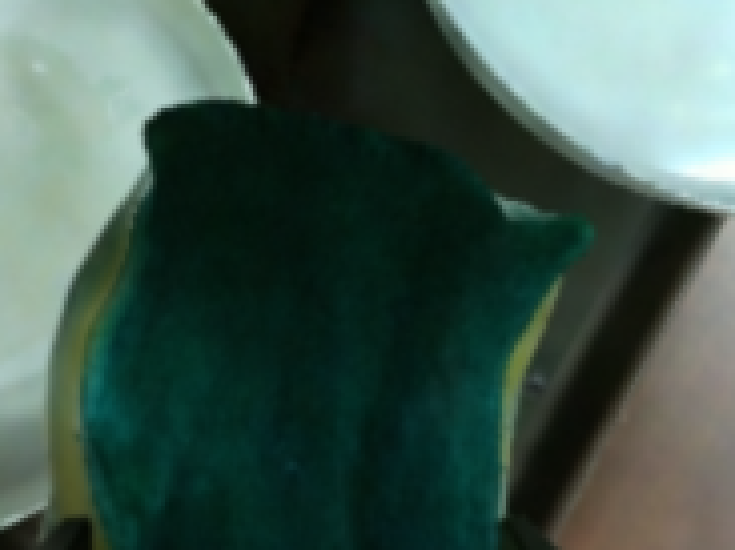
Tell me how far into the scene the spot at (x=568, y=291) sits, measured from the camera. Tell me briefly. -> Roughly 22.6 cm from the viewpoint.
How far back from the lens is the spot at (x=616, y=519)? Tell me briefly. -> About 22.0 cm.
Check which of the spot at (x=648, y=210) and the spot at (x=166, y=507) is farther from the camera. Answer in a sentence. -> The farther one is the spot at (x=648, y=210).
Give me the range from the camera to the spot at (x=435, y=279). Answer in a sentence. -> The spot at (x=435, y=279) sits about 9.0 cm away.
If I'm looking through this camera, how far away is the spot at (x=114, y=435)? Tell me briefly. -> 8.4 cm or so.
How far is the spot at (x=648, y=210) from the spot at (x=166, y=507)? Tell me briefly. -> approx 19.7 cm
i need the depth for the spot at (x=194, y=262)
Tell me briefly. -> 9.9 cm from the camera.
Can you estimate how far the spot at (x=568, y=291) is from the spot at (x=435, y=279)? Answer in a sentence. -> They're about 14.5 cm apart.
